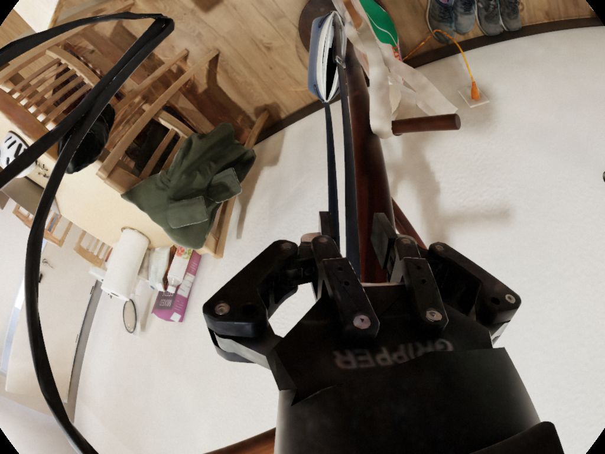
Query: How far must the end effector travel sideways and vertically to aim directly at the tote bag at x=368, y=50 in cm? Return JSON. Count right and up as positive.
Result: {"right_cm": 6.7, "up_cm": 17.9}
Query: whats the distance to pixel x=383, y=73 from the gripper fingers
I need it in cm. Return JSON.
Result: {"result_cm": 27.4}
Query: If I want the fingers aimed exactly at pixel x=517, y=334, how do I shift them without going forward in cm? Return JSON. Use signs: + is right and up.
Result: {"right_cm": 33.2, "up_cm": -21.6}
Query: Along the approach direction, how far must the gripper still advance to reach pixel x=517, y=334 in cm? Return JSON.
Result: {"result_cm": 2.4}
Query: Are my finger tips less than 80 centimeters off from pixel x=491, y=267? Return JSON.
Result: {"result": true}
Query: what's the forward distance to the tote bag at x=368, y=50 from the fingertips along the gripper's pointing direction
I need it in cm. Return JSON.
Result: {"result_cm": 26.2}
